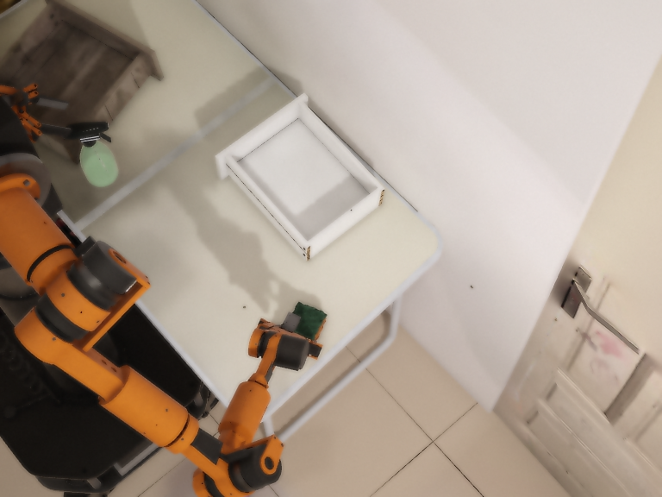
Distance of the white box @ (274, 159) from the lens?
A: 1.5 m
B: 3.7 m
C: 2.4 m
C
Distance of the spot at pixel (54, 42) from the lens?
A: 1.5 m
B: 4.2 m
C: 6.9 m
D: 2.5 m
D
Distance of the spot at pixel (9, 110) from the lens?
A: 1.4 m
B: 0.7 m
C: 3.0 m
A
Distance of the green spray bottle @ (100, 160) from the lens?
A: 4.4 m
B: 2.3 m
B
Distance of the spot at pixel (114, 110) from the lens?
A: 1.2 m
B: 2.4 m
B
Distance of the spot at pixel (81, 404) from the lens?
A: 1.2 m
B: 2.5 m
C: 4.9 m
B
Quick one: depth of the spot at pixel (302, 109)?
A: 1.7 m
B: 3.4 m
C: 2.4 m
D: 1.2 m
C
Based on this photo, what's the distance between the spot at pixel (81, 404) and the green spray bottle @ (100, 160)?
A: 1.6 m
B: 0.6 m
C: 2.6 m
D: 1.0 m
B
